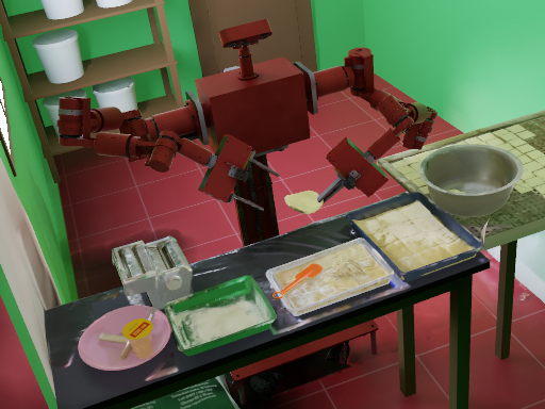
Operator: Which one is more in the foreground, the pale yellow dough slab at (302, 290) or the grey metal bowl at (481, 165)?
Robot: the pale yellow dough slab
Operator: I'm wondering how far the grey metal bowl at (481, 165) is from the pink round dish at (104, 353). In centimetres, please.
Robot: 126 centimeters
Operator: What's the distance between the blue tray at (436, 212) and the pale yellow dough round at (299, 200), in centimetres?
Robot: 42 centimeters
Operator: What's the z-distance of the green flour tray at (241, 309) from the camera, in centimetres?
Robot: 188 centimeters
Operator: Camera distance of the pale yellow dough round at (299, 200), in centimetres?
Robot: 200 centimeters
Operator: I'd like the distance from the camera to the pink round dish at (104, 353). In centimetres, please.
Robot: 181 centimeters
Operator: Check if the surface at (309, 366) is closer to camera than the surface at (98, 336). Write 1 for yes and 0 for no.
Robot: 0
